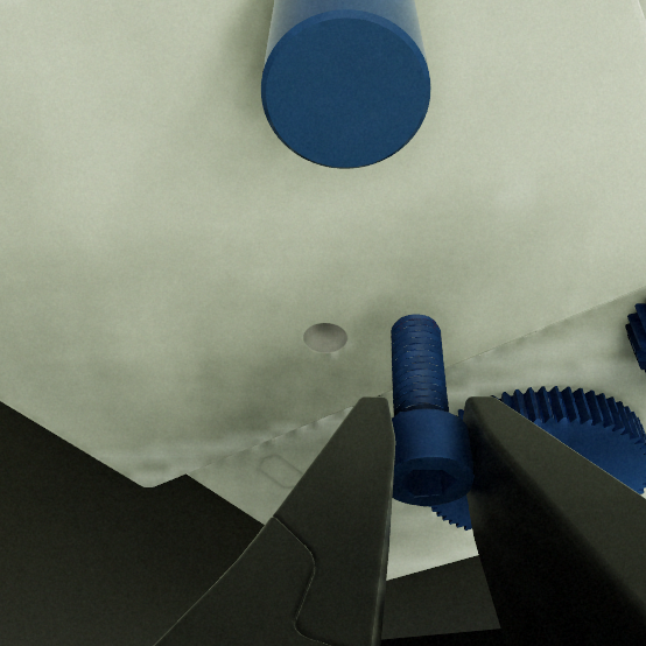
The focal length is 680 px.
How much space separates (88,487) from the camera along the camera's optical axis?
0.740 ft

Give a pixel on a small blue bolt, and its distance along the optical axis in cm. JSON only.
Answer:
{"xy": [425, 474], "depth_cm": 9.8}

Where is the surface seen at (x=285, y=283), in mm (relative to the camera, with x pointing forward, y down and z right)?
(132, -8, -7)

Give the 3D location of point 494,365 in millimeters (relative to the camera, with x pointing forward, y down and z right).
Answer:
(169, 11, 43)

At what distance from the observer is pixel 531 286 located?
13.1 centimetres

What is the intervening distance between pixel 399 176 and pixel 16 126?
61mm

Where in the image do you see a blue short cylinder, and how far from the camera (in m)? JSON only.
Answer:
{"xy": [365, 41], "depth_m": 0.061}

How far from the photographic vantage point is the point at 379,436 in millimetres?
83

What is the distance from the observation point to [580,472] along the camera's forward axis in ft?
0.24

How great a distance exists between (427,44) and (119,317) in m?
0.08

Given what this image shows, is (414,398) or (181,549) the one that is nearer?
(414,398)

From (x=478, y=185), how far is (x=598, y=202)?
2.1 cm

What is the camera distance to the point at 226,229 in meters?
0.12

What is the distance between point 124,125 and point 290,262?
0.04 meters

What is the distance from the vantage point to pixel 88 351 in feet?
0.48

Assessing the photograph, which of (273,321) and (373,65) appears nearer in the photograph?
(373,65)

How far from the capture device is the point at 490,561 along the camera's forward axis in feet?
0.28

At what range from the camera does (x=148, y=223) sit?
12.2 cm

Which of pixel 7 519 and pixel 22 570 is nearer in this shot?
pixel 7 519
